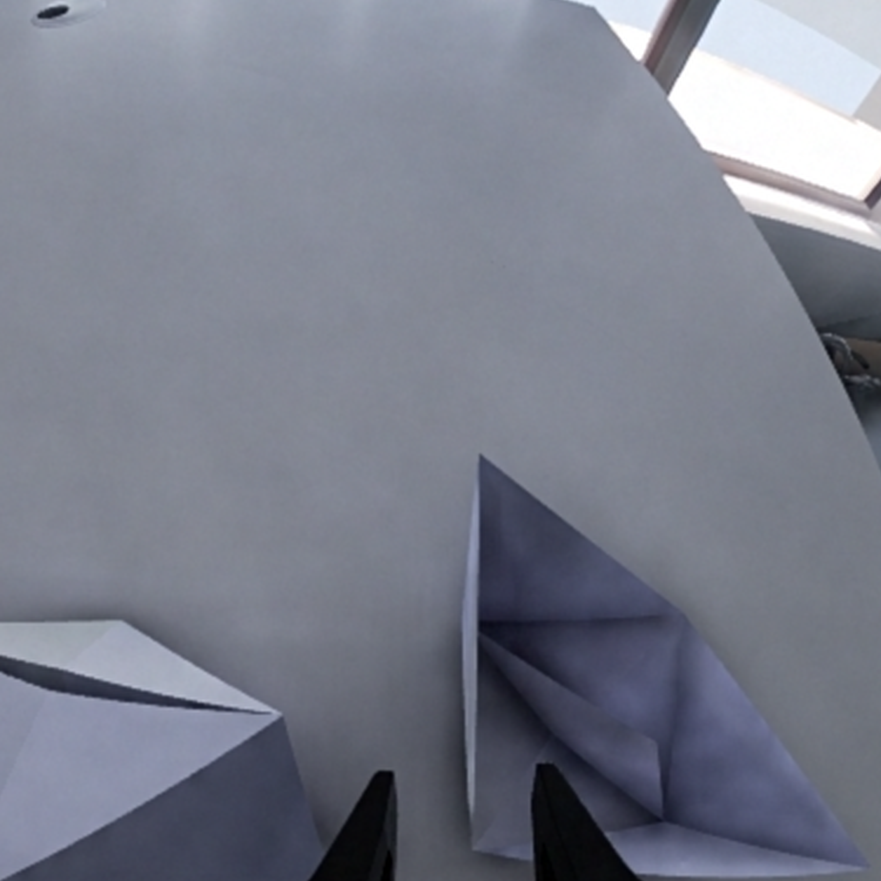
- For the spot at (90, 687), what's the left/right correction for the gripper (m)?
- Left: 0.082 m
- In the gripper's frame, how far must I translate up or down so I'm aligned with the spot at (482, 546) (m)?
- Up: 0.011 m
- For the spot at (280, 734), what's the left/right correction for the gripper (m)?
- Left: 0.038 m
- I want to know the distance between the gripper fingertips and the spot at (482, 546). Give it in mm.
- 72 mm
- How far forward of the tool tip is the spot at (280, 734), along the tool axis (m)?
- 0.014 m
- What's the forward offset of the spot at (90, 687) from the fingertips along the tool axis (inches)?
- 0.4 in
